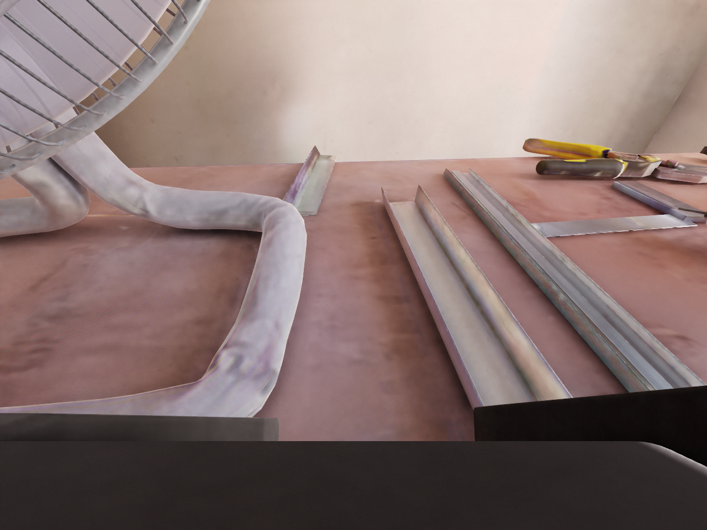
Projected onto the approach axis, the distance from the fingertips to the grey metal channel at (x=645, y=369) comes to 0.089m.
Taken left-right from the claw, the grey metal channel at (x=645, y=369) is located 0.173m right.
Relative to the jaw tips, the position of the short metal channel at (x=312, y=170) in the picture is higher.
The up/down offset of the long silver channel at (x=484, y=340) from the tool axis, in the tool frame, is 0.014m up.
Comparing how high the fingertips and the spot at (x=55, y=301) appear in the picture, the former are lower.
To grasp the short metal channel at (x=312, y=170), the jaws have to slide left.
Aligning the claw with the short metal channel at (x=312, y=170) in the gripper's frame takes 0.070m left and 0.238m up.
